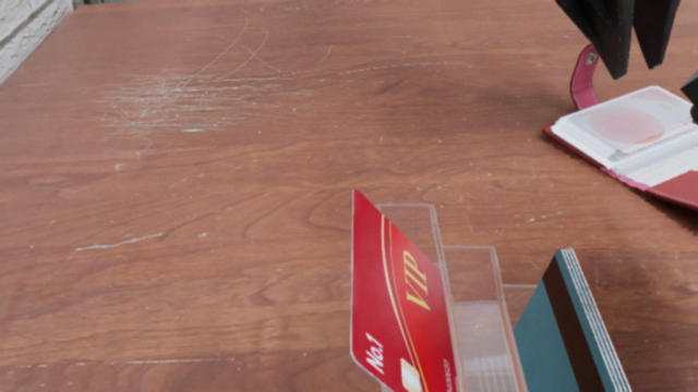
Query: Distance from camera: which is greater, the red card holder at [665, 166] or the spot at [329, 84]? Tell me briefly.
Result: The spot at [329, 84], I'd say.
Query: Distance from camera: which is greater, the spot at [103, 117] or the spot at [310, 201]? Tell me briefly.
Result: The spot at [103, 117], I'd say.
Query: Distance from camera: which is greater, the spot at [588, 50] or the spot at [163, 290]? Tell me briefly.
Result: The spot at [588, 50], I'd say.
